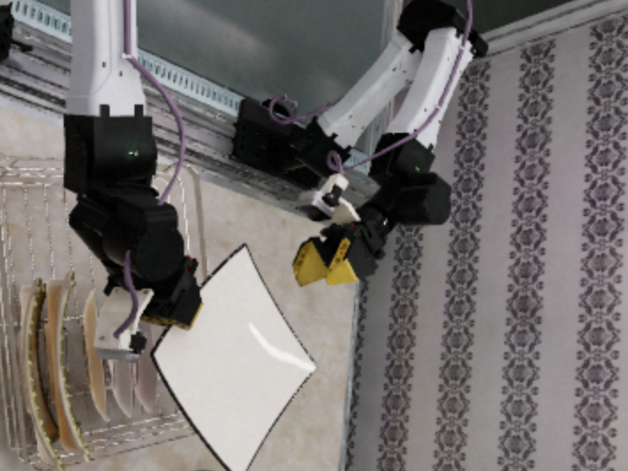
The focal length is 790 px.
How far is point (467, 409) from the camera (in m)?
1.399
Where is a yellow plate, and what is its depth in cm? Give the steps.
Location: (30, 317)
Edges: (28, 285), (47, 463)
Apparent size = sqrt((47 - 28)**2 + (463 - 285)**2) = 179 px
Real size ~ 20.5 cm
Depth = focal length * real size / apparent size = 790 * 20.5 / 179 = 90.5 cm
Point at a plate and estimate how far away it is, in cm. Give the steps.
Location: (94, 376)
Edges: (88, 299), (101, 415)
Apparent size = sqrt((101 - 88)**2 + (415 - 299)**2) = 117 px
Real size ~ 15.4 cm
Depth = focal length * real size / apparent size = 790 * 15.4 / 117 = 104.0 cm
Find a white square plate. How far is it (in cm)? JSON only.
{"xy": [252, 379], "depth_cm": 101.2}
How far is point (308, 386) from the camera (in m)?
1.463
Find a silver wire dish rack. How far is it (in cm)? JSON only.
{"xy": [22, 418], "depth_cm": 97.8}
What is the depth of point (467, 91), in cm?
153.8
